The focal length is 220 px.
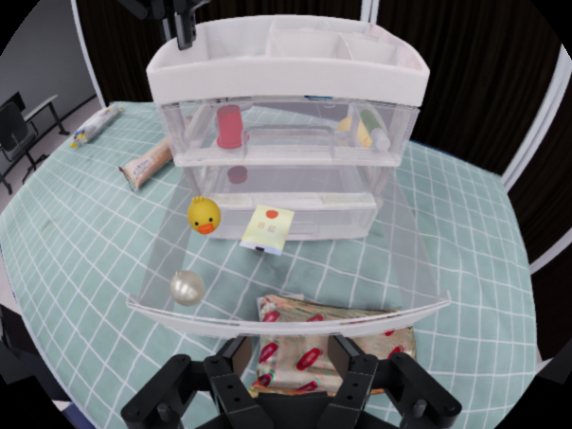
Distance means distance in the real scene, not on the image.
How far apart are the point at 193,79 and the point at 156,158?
0.932ft

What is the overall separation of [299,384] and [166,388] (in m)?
0.112

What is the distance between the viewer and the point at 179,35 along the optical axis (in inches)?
5.64

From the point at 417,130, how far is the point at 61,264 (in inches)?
34.83

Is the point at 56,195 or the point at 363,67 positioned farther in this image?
the point at 56,195

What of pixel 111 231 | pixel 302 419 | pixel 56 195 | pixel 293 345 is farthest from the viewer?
pixel 56 195

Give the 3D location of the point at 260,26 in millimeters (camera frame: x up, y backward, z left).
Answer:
(229, -206, 30)

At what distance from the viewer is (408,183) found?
0.361 meters

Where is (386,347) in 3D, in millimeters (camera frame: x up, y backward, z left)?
(-117, -161, -90)

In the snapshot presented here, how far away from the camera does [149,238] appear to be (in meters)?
0.285

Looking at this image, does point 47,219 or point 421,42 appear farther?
point 421,42

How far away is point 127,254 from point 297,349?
0.269 m

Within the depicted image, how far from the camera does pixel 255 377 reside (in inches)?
7.23

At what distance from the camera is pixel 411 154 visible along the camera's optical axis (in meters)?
0.416

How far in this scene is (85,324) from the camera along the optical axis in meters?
0.194

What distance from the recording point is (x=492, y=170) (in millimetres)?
444

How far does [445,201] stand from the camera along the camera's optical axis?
33.5 centimetres

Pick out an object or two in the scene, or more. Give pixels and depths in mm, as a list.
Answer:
- yellow packet [257, 236]: 194 mm
- yellow chick [205, 211]: 186 mm
- brown snack packet [158, 158]: 357 mm
